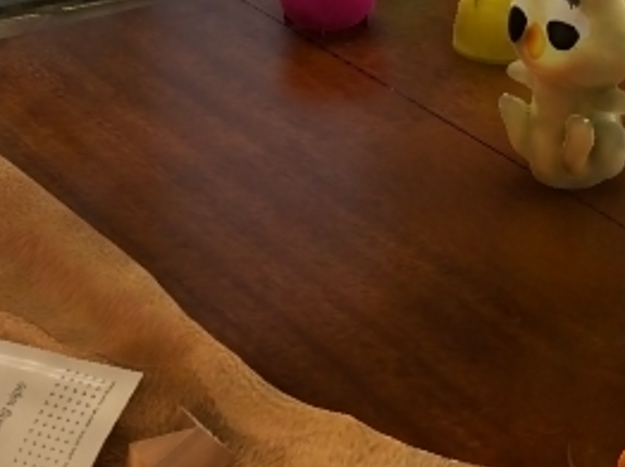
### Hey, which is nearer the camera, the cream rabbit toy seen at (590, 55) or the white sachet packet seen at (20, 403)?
The white sachet packet.

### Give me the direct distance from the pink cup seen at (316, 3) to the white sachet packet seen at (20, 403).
~416 mm.

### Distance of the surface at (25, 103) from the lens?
~1017 mm.

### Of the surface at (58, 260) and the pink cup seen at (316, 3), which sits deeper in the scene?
The pink cup seen at (316, 3).

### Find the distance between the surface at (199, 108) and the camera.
~1000 mm.

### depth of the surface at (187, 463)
~671 mm.

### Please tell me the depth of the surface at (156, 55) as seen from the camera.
~1067 mm.

